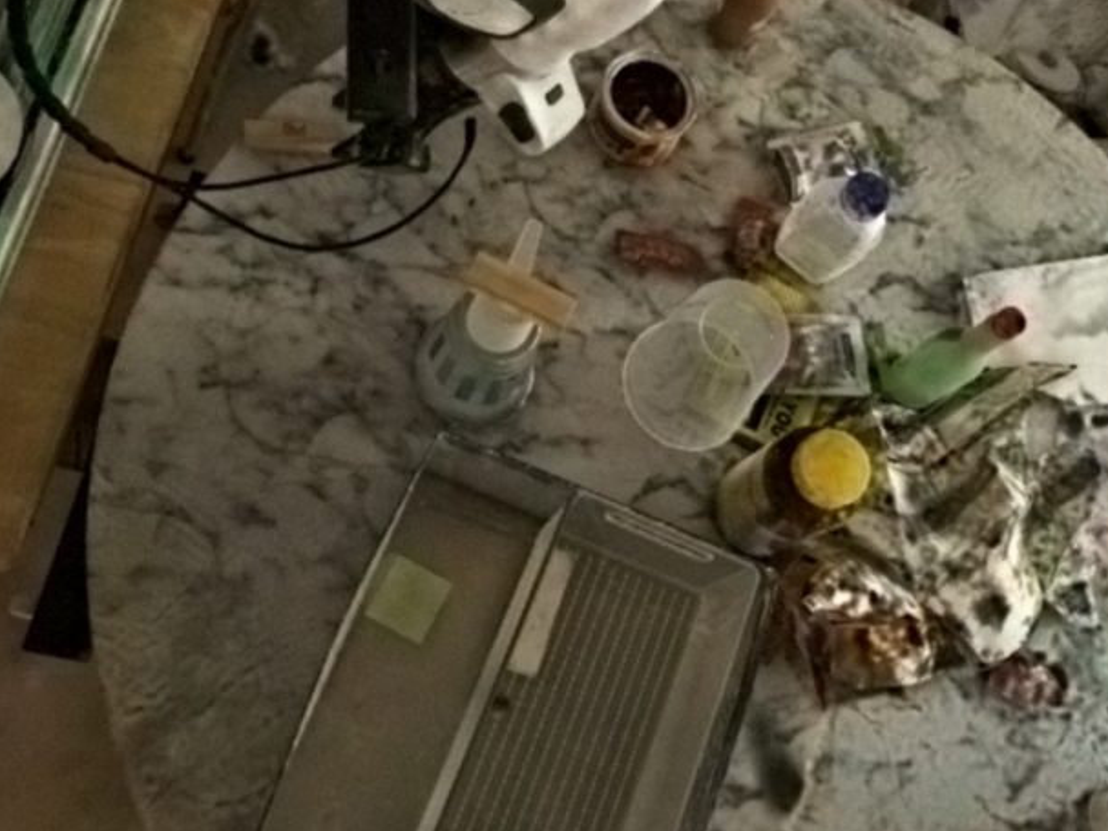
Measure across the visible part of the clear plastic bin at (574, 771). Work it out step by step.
Physical size ~ 16.6 cm
Edge pixels: (483, 668), (702, 752)
Size in the image = sqrt((702 - 483)**2 + (752 - 668)**2) = 235 px
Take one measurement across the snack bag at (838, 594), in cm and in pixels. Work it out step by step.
Physical size ~ 12.5 cm
Edge pixels: (822, 540), (868, 688)
Size in the image = sqrt((868 - 822)**2 + (688 - 540)**2) = 155 px
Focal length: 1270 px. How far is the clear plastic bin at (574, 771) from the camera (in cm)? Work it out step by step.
Depth = focal length * physical size / size in the image = 1270 * 16.6 / 235 = 89.7 cm
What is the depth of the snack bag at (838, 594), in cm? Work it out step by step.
Depth = focal length * physical size / size in the image = 1270 * 12.5 / 155 = 102.4 cm
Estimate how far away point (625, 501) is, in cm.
102.9
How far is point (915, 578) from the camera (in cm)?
102.4
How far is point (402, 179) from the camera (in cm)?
106.1
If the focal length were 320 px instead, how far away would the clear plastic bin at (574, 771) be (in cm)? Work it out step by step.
Depth = focal length * physical size / size in the image = 320 * 16.6 / 235 = 22.6 cm
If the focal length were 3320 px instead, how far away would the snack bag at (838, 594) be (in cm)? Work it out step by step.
Depth = focal length * physical size / size in the image = 3320 * 12.5 / 155 = 267.7 cm
